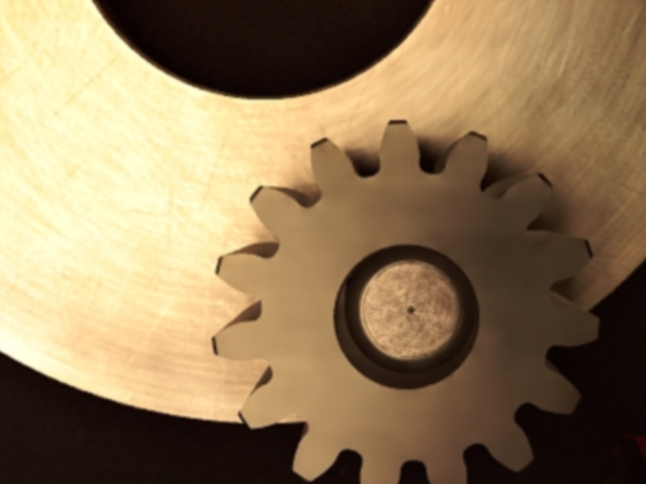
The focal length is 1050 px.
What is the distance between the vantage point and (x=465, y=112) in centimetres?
13.7

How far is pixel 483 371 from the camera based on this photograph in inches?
4.45

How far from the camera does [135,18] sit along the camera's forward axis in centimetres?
14.7

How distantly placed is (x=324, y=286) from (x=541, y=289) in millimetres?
23

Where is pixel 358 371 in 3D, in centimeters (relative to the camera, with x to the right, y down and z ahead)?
(0.4, 1.4, 11.4)

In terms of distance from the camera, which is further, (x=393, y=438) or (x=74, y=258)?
(x=74, y=258)

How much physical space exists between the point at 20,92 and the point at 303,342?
0.06 meters

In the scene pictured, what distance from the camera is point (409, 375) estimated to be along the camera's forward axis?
120mm

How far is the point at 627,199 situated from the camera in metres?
0.14

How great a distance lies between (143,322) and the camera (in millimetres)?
141

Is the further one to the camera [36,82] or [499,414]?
[36,82]

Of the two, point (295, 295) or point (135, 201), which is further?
point (135, 201)

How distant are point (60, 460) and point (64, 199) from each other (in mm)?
38

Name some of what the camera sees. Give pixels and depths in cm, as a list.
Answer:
- silver gear (441,207): 11.2 cm

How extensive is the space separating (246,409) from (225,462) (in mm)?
37

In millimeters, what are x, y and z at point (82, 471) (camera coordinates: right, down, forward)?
(-34, 32, 150)

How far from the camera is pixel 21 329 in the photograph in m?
0.14

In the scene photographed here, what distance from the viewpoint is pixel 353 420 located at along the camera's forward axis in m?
0.11
